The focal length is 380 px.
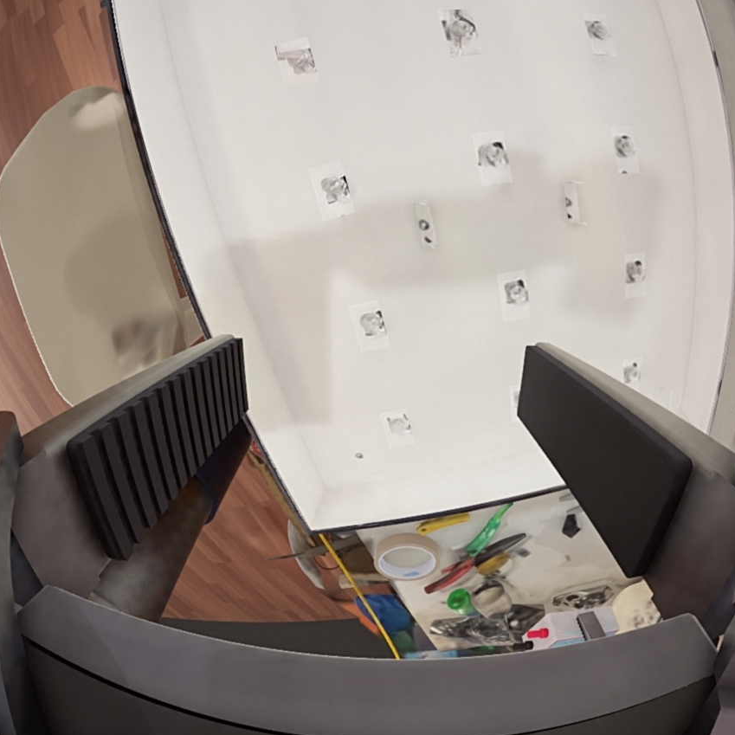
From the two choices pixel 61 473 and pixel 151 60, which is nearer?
pixel 61 473

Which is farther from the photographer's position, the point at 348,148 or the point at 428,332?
the point at 428,332

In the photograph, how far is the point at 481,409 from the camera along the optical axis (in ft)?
1.194

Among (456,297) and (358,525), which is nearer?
(456,297)

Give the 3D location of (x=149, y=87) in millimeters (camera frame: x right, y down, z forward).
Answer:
(-176, -225, 217)

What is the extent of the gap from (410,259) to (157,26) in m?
0.309

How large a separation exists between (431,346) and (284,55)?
27.8 cm

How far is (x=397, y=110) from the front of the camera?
24.7 centimetres

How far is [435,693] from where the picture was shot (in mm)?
14

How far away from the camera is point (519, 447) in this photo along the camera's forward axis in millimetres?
384

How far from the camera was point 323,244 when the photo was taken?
0.977 ft

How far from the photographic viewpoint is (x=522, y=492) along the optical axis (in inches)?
15.09

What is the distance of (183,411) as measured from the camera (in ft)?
0.220

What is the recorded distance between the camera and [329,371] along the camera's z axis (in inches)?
13.80

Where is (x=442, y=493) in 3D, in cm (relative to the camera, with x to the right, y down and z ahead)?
(8.2, 13.7, 39.9)

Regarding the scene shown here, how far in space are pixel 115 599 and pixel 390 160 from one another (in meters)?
0.540

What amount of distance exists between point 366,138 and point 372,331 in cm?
16.1
